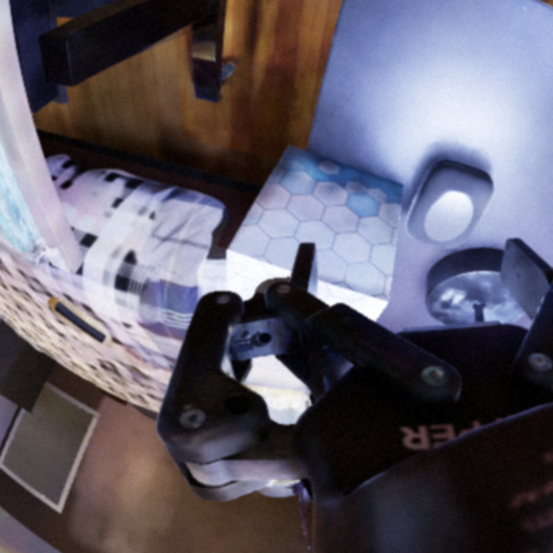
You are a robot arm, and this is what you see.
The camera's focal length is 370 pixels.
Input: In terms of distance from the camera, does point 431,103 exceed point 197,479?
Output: Yes
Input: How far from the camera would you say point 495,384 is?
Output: About 7.1 centimeters.
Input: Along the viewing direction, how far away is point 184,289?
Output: Looks like 75.5 centimeters.
